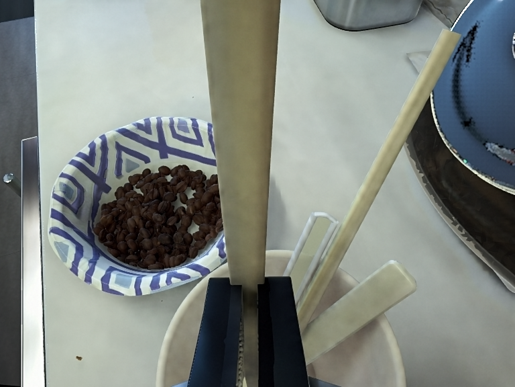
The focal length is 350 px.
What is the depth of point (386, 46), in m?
0.404
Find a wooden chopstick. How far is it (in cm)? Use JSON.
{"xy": [381, 170], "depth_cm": 11.7}
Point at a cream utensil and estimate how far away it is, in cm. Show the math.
Location: (312, 241)
Edge pixels: (294, 251), (318, 263)
Apparent span = sqrt((318 - 294)^2 + (263 - 251)^2) = 27 px
Physical span ≈ 1.1 cm
Depth = focal length * physical span / apparent span = 350 * 1.1 / 27 = 14.3 cm
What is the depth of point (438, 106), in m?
0.197
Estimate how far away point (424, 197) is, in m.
0.299
